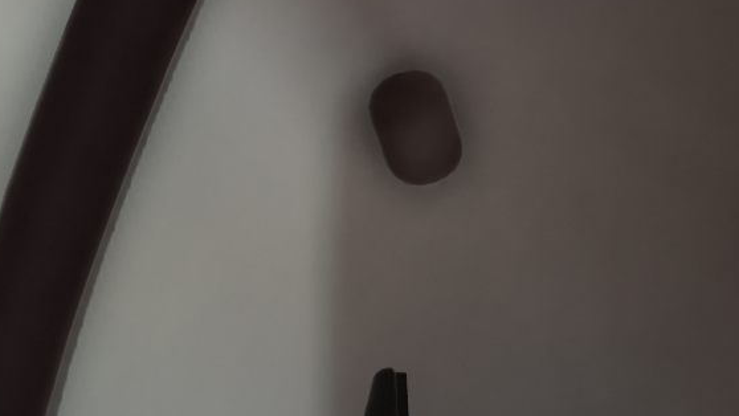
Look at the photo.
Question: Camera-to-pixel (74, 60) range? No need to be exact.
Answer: 13 centimeters.

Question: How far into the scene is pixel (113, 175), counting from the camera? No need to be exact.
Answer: 14 centimeters.

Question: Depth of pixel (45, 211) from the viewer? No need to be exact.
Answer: 14 centimeters.

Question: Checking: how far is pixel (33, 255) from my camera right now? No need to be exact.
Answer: 14 centimeters.

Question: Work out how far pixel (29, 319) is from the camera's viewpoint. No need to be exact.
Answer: 14 centimeters.

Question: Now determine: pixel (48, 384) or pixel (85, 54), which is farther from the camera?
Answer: Pixel (48, 384).

